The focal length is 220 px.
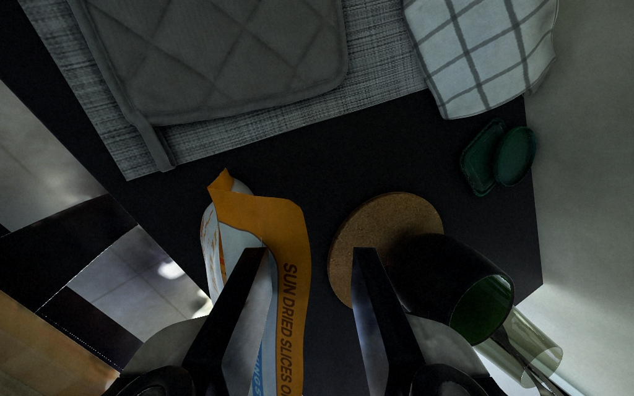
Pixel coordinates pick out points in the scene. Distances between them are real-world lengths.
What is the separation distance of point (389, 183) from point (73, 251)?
469mm

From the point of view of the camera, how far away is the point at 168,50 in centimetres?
18.0

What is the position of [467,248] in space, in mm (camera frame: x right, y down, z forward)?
(161, 54, 237)

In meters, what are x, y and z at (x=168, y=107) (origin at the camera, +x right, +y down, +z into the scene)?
(-0.127, -0.077, 0.190)

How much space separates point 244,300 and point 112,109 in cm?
22.7

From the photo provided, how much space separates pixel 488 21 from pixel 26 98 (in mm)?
399

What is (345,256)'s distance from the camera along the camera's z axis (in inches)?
11.21

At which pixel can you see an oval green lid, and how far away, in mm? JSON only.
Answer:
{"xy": [510, 165], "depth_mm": 333}

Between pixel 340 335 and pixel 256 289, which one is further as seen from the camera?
pixel 340 335

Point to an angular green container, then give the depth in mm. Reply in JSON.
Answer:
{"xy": [480, 171], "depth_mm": 323}

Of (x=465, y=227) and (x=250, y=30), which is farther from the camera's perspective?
(x=465, y=227)

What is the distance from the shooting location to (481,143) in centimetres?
30.8

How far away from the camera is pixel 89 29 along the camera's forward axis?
0.164m

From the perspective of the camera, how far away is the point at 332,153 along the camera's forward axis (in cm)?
25.5

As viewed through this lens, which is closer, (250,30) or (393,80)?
(250,30)

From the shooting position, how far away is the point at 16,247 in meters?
0.269

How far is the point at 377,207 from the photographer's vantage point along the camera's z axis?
0.280m

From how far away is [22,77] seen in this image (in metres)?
0.167

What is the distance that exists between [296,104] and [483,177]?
0.294 metres
